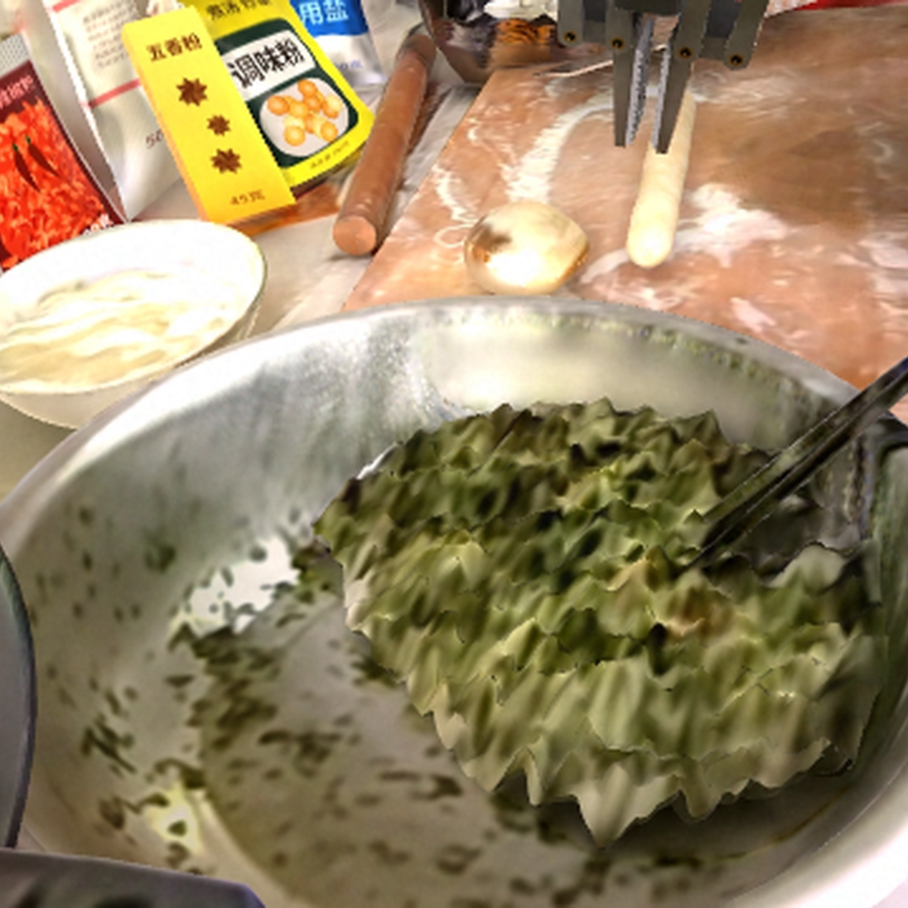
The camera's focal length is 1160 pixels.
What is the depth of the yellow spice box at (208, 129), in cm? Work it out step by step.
Physical size: about 14.8 cm
Edges: (152, 17), (253, 219)
Size in the image = sqrt((253 - 152)^2 + (219 - 17)^2) = 226 px
Distance = focal length * physical size / size in the image = 1160 * 14.8 / 226 = 76.0 cm
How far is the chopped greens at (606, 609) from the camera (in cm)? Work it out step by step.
Physical size: about 17.7 cm
Edges: (391, 678), (857, 530)
Size in the image = sqrt((857 - 391)^2 + (678 - 530)^2) = 489 px
Distance = focal length * physical size / size in the image = 1160 * 17.7 / 489 = 42.0 cm
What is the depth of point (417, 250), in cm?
69.3
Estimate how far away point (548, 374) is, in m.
0.515
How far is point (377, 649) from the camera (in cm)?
46.2
